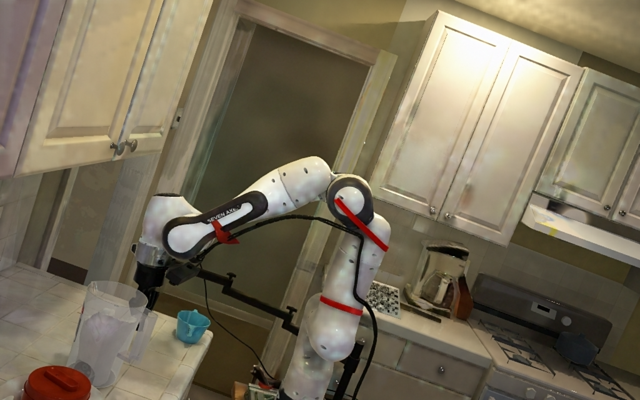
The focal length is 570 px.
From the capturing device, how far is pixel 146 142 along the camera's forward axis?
4.836 ft

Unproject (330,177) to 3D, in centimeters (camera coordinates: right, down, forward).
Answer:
(2.6, -5.3, 137.9)

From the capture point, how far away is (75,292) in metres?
1.68

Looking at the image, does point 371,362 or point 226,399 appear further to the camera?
point 226,399

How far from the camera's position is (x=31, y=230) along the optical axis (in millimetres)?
1759

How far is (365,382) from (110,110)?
1882 mm

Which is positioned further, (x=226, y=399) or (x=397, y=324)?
(x=226, y=399)

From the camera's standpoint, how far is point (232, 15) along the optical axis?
2.96 meters

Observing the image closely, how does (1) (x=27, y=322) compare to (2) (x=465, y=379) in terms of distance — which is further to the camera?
(2) (x=465, y=379)

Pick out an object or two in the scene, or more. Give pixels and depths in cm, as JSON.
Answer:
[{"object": "clear jug", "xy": [117, 297], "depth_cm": 134.7}, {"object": "coffee maker", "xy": [447, 260], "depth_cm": 293.2}, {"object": "blue cup", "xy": [193, 321], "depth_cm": 169.5}]

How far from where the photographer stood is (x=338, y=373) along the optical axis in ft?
8.55

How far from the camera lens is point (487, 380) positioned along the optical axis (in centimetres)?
256.6

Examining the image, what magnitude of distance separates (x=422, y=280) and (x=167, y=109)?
1.81 metres

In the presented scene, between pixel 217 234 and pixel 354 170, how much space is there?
1832 mm

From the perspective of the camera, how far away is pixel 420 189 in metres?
2.77

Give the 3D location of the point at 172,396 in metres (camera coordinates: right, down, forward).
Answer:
(-0.346, 0.460, 1.343)

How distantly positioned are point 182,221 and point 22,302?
1.833 feet

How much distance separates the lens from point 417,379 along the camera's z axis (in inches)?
102.89
